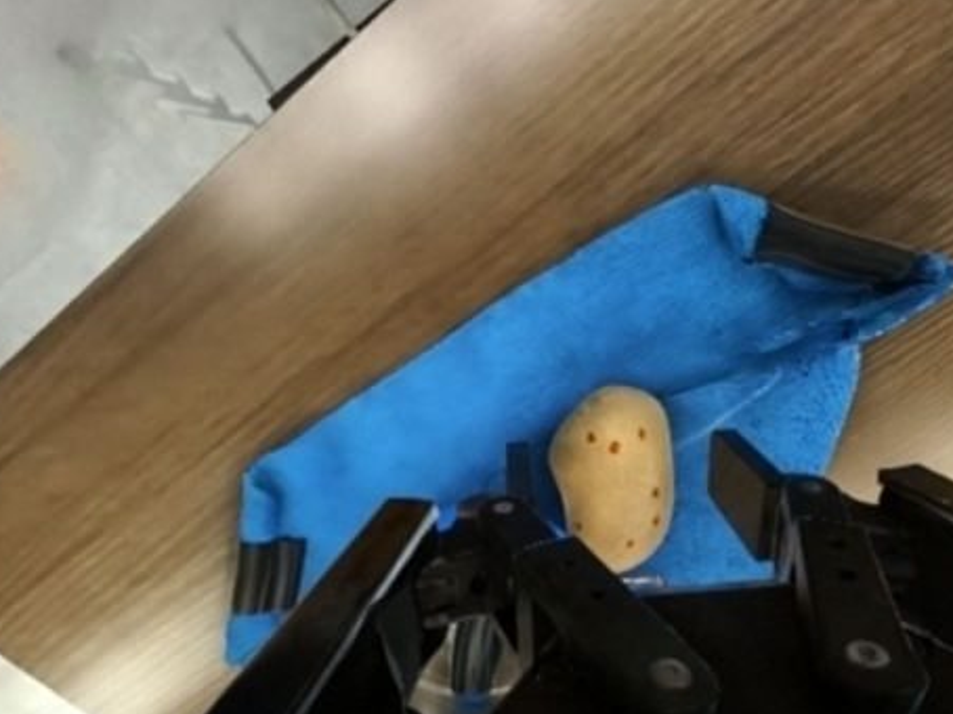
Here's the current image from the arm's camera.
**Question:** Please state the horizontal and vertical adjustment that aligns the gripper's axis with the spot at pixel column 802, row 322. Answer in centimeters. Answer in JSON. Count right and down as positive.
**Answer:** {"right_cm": 6.5, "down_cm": -3.4}

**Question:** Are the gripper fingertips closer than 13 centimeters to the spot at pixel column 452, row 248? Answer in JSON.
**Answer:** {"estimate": true}

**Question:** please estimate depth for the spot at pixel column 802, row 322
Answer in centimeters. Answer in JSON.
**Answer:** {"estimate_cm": 18.9}

